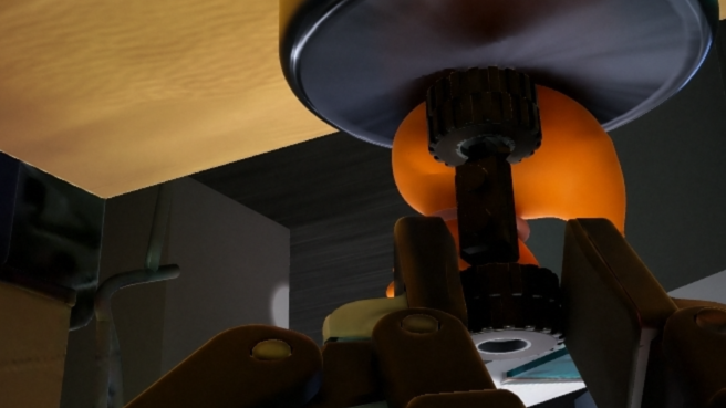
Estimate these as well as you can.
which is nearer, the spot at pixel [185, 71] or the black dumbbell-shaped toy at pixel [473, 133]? black dumbbell-shaped toy at pixel [473, 133]
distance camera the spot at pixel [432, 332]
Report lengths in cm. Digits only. 12.2
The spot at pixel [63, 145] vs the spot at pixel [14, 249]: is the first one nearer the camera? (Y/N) Y
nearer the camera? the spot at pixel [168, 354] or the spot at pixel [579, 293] spot at pixel [579, 293]
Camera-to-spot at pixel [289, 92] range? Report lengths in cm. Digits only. 45.2
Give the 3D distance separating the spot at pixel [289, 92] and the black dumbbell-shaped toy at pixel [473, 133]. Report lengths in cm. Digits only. 28.0
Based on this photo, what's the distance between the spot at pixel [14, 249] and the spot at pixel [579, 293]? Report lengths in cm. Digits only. 159.1
